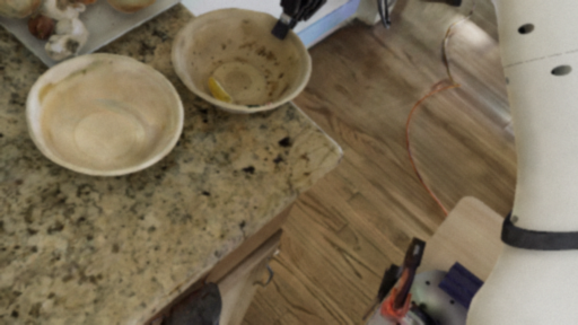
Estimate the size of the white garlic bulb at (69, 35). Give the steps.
Actual span ~ 7.0 cm
Edges: (55, 60), (79, 19)
Span in the image = sqrt((79 - 55)**2 + (60 - 19)**2) = 48 px
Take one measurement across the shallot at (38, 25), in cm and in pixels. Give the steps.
Actual span ~ 3.7 cm
Edges: (28, 20), (51, 32)
Span in the image = sqrt((51 - 28)**2 + (32 - 20)**2) = 26 px
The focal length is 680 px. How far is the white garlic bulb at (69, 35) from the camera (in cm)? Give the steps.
Distance from the camera = focal length * actual span / span in the image = 680 * 7.0 / 48 = 99.2 cm
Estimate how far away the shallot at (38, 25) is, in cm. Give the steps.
Distance from the camera = focal length * actual span / span in the image = 680 * 3.7 / 26 = 96.8 cm
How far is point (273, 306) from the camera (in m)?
1.86
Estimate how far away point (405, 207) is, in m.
2.16
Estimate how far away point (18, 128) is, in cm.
93.4
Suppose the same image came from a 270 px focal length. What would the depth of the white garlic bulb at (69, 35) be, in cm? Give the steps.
Distance from the camera = focal length * actual span / span in the image = 270 * 7.0 / 48 = 39.4 cm
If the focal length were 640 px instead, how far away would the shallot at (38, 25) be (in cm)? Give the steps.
Distance from the camera = focal length * actual span / span in the image = 640 * 3.7 / 26 = 91.1 cm
